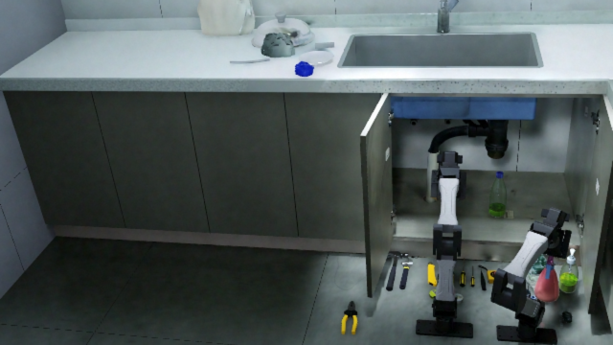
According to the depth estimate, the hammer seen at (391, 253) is 2.82m from the camera.
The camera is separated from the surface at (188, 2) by 3.04m.
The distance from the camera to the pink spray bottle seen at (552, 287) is 2.48m.
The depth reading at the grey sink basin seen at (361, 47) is 2.85m.
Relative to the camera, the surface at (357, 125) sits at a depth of 2.53m.
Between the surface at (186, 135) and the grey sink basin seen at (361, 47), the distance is 0.82m.
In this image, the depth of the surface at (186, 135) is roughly 2.70m.
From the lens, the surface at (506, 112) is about 2.49m away.
